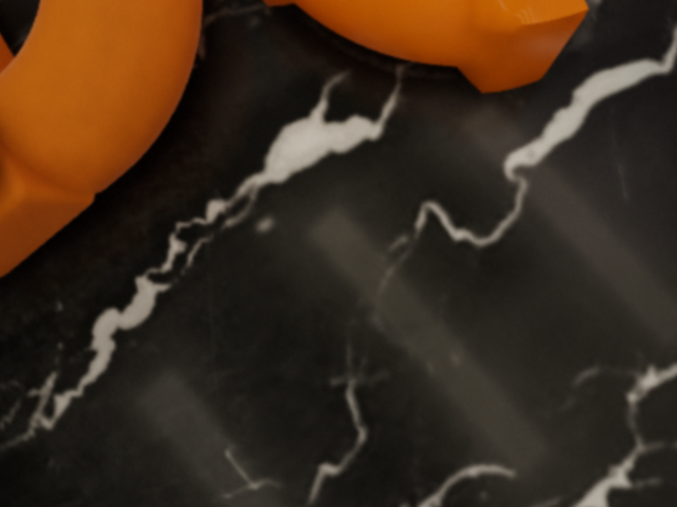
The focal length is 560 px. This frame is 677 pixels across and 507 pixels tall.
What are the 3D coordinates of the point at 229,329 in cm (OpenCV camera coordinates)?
(-2.4, 1.7, 12.8)

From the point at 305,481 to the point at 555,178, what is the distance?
0.089 metres

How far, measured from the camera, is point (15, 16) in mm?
140

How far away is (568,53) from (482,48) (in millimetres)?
36

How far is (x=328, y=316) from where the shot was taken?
127 millimetres

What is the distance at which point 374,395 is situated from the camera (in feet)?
0.407

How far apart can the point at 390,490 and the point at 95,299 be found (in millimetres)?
77

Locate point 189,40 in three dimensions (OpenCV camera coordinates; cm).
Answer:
(-2.9, -4.2, 11.1)

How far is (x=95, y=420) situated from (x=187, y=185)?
0.178 feet

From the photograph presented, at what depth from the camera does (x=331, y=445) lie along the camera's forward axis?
0.404ft

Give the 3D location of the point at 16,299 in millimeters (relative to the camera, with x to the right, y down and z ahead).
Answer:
(-70, 10, 131)

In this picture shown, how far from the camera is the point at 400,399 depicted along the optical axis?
12.3 centimetres

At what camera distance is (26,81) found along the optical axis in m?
0.104

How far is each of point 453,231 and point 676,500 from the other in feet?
0.251

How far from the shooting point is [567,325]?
123mm

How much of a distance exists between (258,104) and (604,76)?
8.5 centimetres

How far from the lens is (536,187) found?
0.128 meters

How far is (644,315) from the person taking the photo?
0.122m
